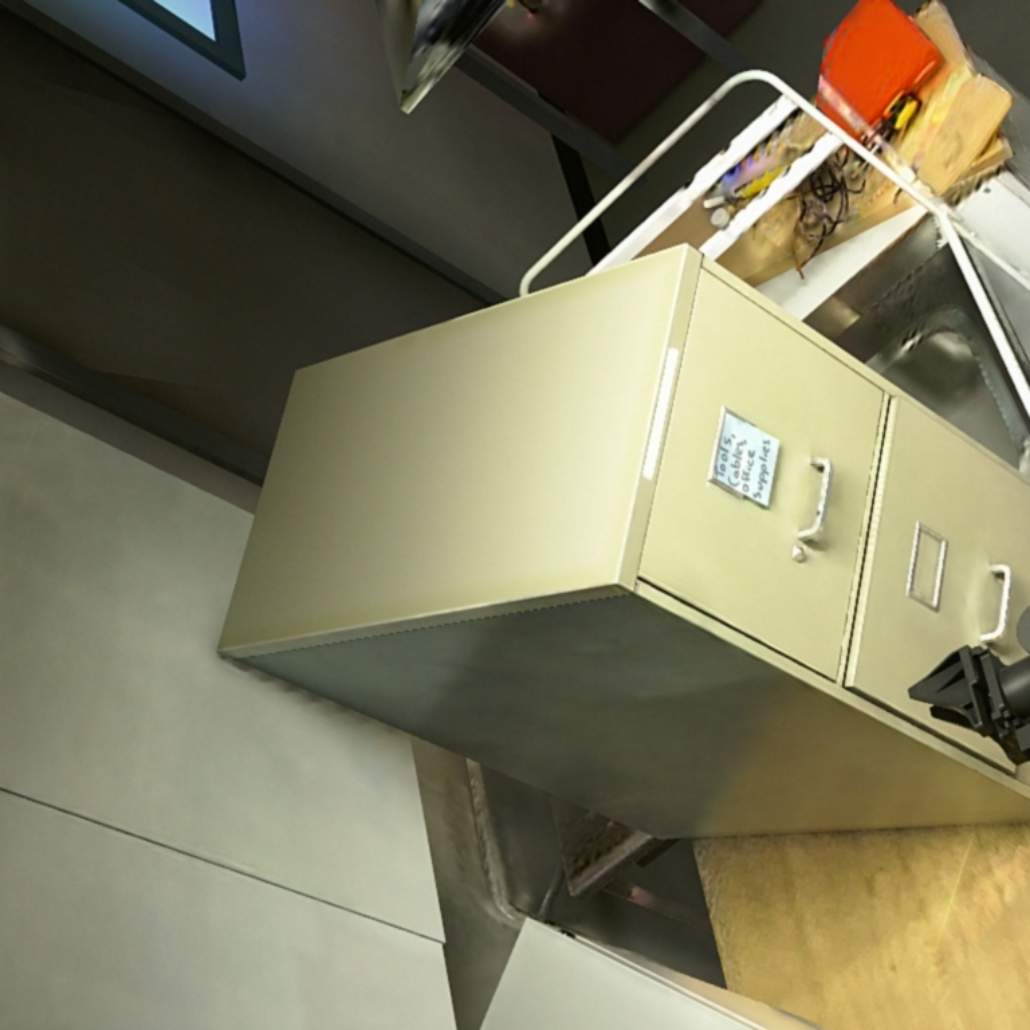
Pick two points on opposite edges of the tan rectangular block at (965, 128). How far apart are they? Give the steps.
True span ≈ 18.4 cm
Endpoints: (927, 188), (995, 82)
Apparent span = √((995 − 927)² + (188 − 82)²) = 126 px
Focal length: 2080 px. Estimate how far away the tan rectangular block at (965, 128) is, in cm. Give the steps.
Distance = focal length × true span / apparent span = 2080 × 18.4 / 126 = 303.7 cm
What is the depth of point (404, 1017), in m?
2.33
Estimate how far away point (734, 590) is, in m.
2.12
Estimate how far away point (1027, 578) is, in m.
2.48
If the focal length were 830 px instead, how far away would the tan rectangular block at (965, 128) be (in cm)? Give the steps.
Distance = focal length × true span / apparent span = 830 × 18.4 / 126 = 121.2 cm
